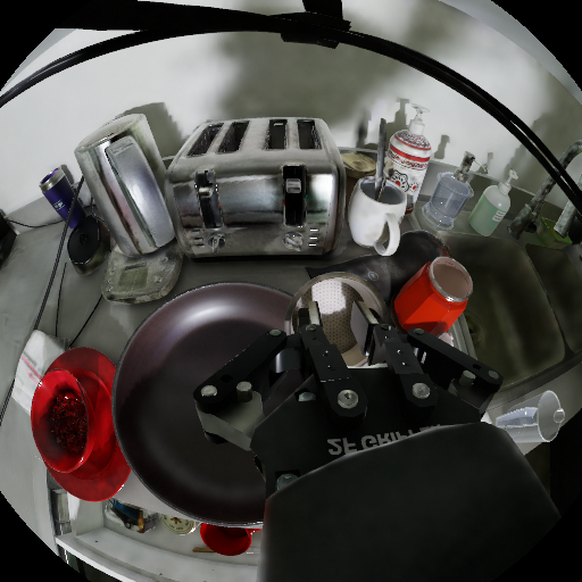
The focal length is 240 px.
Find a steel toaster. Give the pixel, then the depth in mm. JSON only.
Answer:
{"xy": [283, 213], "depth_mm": 328}

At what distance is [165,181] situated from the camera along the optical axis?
29.0cm

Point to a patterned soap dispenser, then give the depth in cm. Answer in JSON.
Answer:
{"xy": [409, 159], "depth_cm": 36.8}

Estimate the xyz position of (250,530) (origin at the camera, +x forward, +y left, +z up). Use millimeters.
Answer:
(268, 69, -410)

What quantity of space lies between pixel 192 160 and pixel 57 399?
1.431 ft

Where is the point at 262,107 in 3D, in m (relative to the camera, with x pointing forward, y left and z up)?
(0.394, 0.059, 0.373)

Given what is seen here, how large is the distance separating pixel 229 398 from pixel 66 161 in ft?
2.549

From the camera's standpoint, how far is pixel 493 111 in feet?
0.176

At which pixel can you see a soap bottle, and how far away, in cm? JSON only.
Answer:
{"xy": [496, 205], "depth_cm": 40.9}

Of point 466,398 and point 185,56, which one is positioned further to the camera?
point 185,56

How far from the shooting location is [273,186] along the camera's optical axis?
30.3cm

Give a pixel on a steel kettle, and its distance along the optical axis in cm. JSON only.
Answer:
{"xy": [138, 163], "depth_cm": 23.4}

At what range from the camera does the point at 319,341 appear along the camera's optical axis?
112 mm

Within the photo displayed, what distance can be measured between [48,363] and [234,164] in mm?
493

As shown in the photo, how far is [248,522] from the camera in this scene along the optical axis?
17.1cm

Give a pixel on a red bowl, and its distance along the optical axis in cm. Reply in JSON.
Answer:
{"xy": [44, 399], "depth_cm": 22.4}

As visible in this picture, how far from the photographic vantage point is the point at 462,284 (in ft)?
0.946

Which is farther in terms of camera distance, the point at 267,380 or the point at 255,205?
the point at 255,205

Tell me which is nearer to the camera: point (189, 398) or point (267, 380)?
point (267, 380)

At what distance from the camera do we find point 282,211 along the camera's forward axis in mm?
328

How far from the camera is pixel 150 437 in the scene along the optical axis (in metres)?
0.250

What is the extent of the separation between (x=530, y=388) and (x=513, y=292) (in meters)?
0.375
